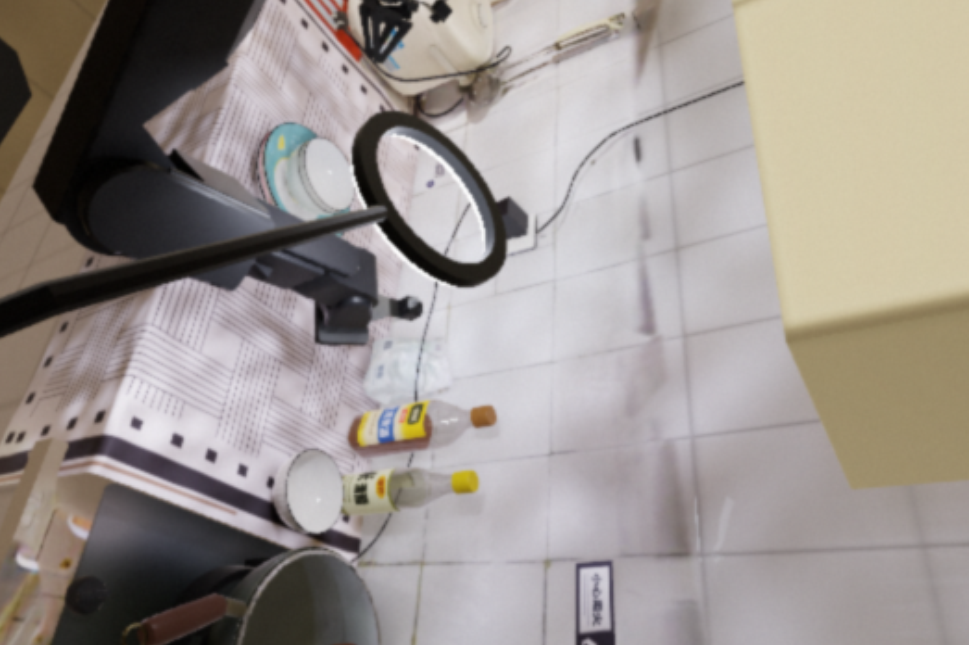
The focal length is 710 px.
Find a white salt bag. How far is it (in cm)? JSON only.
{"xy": [402, 358], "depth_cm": 119.1}
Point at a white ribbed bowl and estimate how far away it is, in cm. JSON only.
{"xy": [301, 493], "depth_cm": 103.0}
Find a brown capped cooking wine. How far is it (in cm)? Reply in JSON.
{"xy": [399, 432], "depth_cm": 108.6}
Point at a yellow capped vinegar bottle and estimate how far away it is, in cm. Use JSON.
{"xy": [358, 490], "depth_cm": 105.9}
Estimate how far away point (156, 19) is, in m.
0.518
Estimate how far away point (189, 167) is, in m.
0.634
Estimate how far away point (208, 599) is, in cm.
74.3
